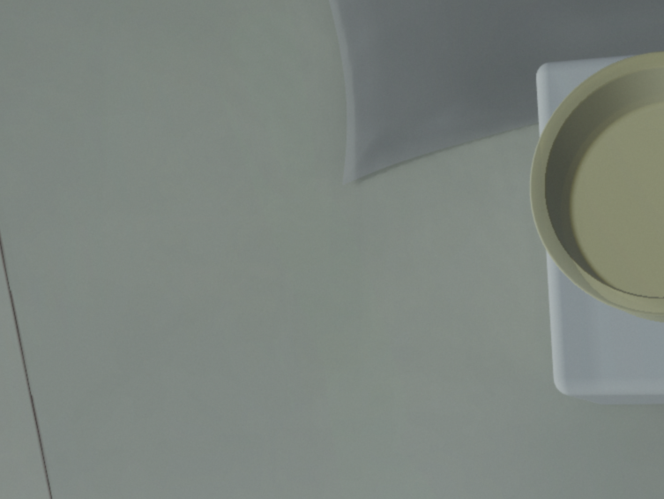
Operator: I want the one farther from the camera, the point at (116, 189) or the point at (536, 495).
Robot: the point at (116, 189)
Operator: I want the one farther from the camera, the point at (292, 413) or the point at (74, 4).
Robot: the point at (74, 4)
Operator: Roughly how far is the point at (536, 495) from the point at (74, 4) in the actual scene?
Robot: 24.8 cm
Operator: Is the point at (88, 476) less than 80 cm out from the lens?
Robot: yes
Operator: distance camera the point at (150, 195)
Robot: 39.1 cm
Operator: Give me the range from the camera to the point at (305, 433).
Robot: 35.2 cm
